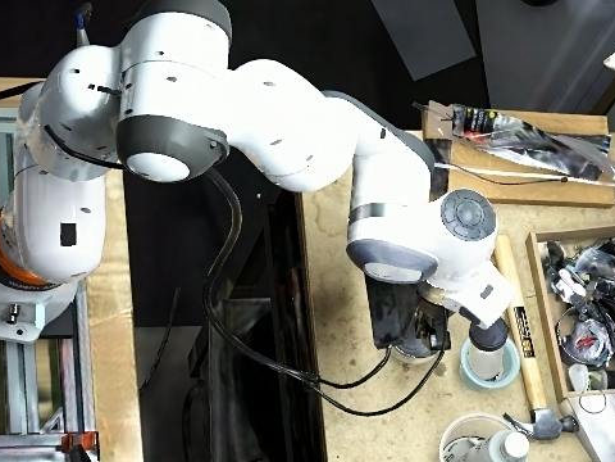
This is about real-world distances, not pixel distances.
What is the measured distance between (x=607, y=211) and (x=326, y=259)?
1.382 feet

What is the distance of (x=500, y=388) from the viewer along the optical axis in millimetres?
3176

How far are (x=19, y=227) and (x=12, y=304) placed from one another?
28.0 centimetres

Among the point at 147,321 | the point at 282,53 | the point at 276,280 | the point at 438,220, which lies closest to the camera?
the point at 438,220

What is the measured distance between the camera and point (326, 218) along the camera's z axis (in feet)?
10.56

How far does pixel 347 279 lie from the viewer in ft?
10.47

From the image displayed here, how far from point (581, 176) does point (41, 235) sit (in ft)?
2.83

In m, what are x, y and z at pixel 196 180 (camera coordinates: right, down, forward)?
(-0.199, -0.091, 4.239)

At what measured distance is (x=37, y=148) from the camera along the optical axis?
270.5cm

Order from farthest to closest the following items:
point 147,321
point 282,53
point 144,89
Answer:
point 282,53
point 147,321
point 144,89

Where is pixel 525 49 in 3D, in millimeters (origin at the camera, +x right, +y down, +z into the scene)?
(385, -319, 4142)

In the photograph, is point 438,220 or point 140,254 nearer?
point 438,220

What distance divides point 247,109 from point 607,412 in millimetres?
849

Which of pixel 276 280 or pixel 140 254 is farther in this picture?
pixel 140 254

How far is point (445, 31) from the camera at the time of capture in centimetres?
448.4

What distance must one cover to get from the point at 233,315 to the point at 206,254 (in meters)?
0.55

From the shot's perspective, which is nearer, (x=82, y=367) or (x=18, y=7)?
(x=82, y=367)

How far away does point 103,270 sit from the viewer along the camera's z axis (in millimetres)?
3246

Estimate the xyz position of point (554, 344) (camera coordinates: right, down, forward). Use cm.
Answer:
(33.2, 15.3, 317.1)

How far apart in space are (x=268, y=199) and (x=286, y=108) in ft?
2.91

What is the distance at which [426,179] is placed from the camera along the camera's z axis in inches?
112.69

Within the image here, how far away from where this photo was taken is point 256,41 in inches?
172.50

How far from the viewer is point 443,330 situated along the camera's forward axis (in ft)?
9.63
